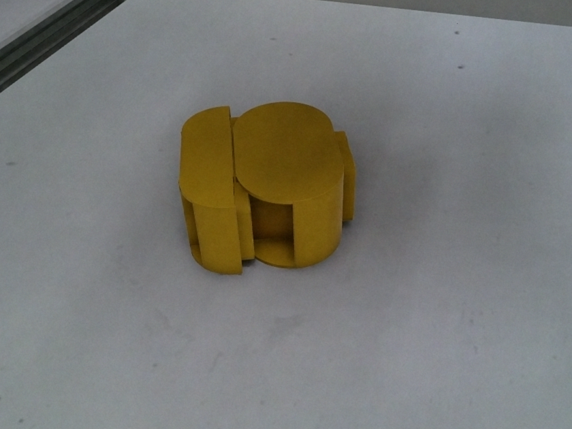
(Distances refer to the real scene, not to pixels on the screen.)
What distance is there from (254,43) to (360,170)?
136 mm

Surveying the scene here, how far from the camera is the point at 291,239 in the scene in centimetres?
24.0

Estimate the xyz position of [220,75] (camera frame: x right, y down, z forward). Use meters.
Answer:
(-0.035, -0.075, 0.342)

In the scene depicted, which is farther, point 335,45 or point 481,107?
point 335,45

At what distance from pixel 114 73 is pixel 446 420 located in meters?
0.255

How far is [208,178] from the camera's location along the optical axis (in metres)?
0.220

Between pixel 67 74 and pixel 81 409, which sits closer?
pixel 81 409

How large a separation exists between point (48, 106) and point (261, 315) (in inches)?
7.07

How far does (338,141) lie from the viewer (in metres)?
0.239

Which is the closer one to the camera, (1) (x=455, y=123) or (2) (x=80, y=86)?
(1) (x=455, y=123)

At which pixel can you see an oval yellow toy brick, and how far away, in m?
[317, 188], 0.213 m

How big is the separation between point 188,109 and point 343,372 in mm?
171

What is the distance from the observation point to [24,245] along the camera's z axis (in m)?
0.245

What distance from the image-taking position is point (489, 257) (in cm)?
23.2

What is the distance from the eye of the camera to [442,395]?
18.9 centimetres

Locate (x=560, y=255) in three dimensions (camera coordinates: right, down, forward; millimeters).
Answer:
(100, 15, 231)

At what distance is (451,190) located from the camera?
0.262 m

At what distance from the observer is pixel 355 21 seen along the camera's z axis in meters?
0.389
